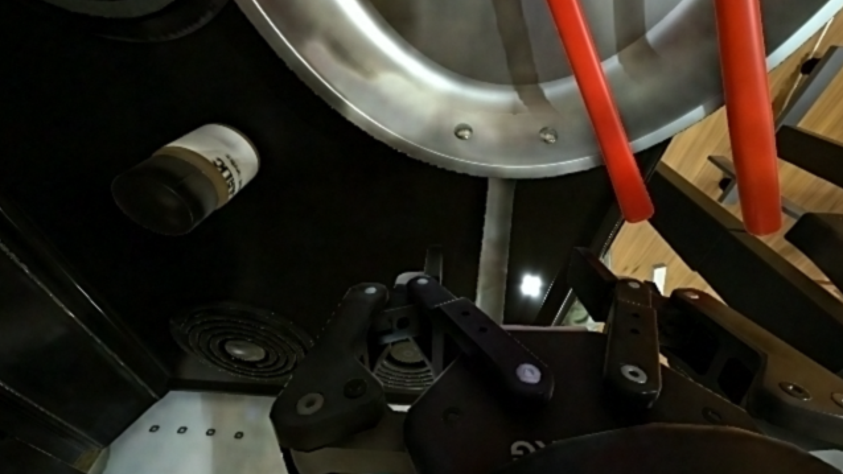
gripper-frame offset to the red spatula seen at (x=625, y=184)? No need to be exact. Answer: It's 8 cm to the right, 3 cm up and 3 cm forward in the gripper's frame.
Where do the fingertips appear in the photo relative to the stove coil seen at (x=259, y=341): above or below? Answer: The fingertips appear above the stove coil seen at (x=259, y=341) in the photo.
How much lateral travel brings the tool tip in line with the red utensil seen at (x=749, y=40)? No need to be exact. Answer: Roughly 11 cm to the right.
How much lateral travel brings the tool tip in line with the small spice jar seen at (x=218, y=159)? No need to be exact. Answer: Roughly 18 cm to the left.
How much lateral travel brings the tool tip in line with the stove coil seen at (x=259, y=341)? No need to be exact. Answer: Roughly 27 cm to the left.
